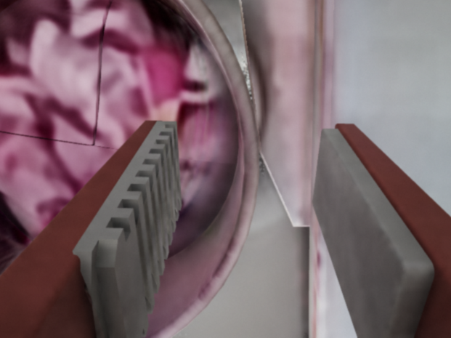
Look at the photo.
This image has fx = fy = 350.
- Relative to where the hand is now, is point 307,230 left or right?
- Right
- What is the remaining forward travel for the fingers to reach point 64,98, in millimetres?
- Around 51 millimetres
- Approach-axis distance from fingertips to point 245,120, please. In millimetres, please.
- Around 16 millimetres
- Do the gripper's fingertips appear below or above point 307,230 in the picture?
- Above
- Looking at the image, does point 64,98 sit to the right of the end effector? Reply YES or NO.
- NO
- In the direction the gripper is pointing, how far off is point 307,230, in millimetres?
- Around 80 millimetres
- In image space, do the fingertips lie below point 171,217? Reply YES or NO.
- NO
